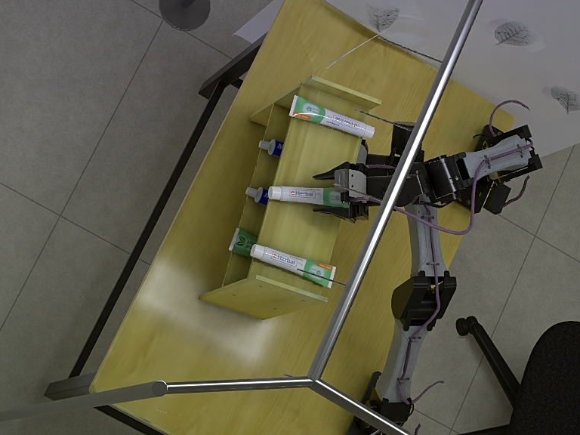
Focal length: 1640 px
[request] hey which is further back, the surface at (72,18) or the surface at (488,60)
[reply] The surface at (72,18)
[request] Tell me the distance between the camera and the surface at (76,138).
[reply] ~4.19 m
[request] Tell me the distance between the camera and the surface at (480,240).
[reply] ~4.53 m
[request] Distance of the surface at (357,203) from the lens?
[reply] ~3.08 m
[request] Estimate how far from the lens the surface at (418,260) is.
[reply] ~3.20 m
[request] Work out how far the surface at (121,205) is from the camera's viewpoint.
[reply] ~4.21 m
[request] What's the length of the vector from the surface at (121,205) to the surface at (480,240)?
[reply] ~1.02 m
